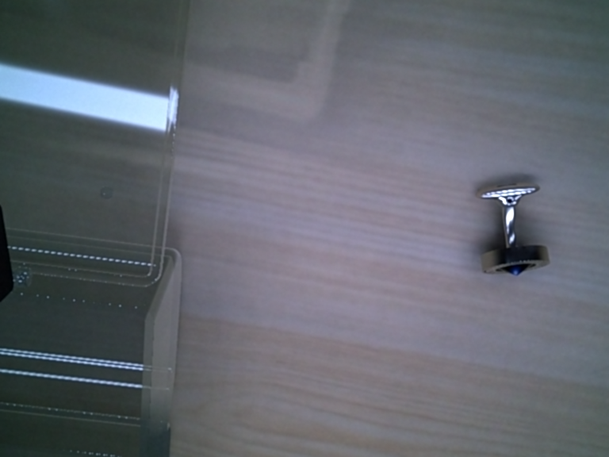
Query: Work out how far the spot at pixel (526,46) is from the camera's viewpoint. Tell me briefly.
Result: Roughly 0.164 m from the viewpoint.
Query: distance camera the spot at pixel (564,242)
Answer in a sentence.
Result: The camera is 0.185 m from the spot at pixel (564,242).
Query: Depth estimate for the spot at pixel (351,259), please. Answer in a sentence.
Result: It's roughly 0.188 m from the lens.
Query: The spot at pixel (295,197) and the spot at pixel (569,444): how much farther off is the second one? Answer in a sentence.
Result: Depth difference is 0.033 m.
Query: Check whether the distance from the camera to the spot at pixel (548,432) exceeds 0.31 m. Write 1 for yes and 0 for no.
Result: 0
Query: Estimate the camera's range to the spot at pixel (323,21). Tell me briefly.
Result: 0.162 m, roughly.
